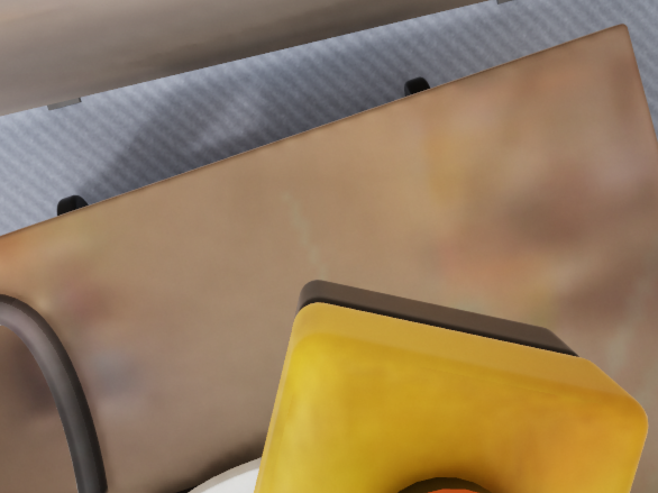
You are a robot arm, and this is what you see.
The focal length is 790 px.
Q: Does the surface at x=160, y=36 fall at a range of less than 430 mm from the camera? Answer yes or no.
A: no
Q: Does the surface at x=524, y=440 fall at a range of less than 200 mm from the camera? Answer yes or no.
A: yes
Q: Does the surface at x=555, y=257 fall at a range of less than 300 mm from the camera? Answer yes or no.
A: no
